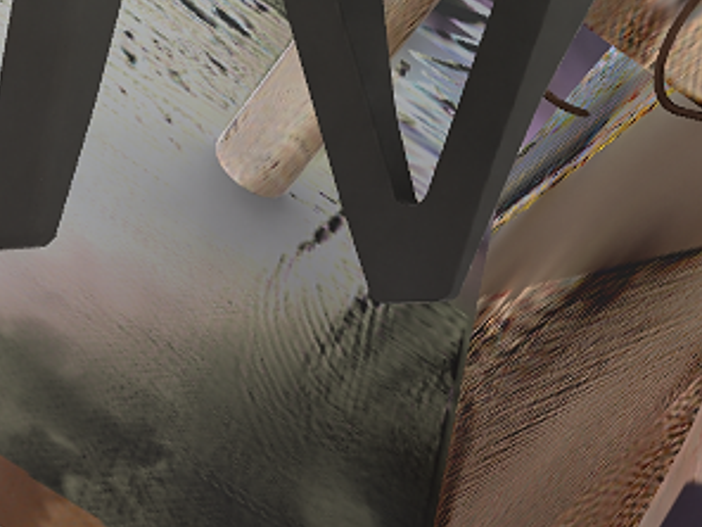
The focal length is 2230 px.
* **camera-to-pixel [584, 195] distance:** 2.03 m
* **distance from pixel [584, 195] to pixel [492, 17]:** 1.71 m
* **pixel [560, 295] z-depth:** 1.92 m
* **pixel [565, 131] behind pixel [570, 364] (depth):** 0.43 m
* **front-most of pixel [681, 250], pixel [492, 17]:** pixel [492, 17]
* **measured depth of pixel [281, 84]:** 2.09 m
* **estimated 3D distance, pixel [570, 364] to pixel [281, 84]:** 0.46 m
